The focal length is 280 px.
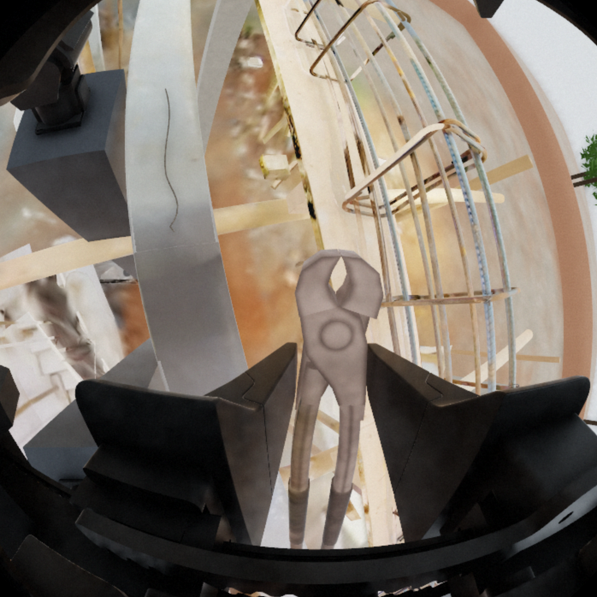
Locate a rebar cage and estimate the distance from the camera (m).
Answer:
[448, 136], 0.271 m

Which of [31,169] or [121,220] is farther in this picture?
[121,220]

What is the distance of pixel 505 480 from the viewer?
0.029 metres

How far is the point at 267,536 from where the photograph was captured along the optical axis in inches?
10.78

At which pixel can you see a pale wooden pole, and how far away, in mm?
(44, 258), 470 mm

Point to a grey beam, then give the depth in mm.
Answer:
[160, 50], 245 mm

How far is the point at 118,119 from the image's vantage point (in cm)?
26.1

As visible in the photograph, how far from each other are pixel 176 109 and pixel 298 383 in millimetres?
335

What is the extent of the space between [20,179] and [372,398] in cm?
43.4

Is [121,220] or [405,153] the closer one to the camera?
[405,153]

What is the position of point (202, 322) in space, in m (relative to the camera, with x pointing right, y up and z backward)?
(-0.096, -0.023, -0.267)

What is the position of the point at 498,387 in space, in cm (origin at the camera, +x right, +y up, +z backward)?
(32.4, -14.4, -35.5)

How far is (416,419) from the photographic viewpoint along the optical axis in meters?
0.059

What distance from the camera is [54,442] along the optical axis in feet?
0.649

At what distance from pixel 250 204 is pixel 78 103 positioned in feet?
1.648

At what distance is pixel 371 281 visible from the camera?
84 millimetres

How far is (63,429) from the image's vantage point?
0.234m

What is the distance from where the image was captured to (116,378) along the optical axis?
513mm

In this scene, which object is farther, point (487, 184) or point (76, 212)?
point (76, 212)

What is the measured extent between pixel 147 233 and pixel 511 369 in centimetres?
50.3
